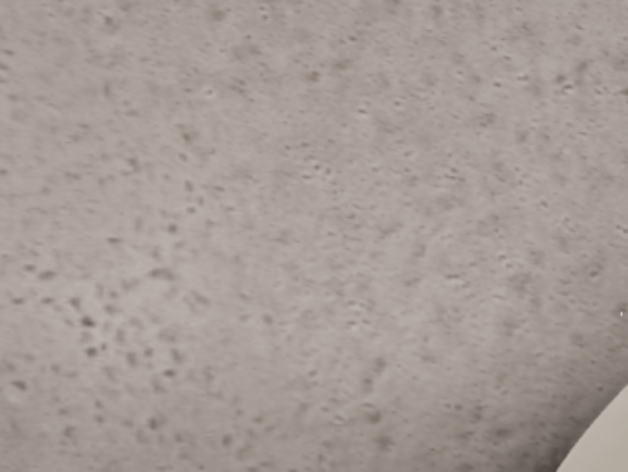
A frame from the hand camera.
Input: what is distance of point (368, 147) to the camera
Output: Looks like 11.5 inches.
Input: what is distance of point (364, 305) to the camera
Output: Looks like 10.9 inches.
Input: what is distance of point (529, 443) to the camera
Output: Looks like 10.7 inches.
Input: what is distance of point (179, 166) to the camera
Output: Looks like 11.0 inches.
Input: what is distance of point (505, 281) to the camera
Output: Looks like 11.2 inches.
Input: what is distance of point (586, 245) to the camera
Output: Looks like 11.6 inches.
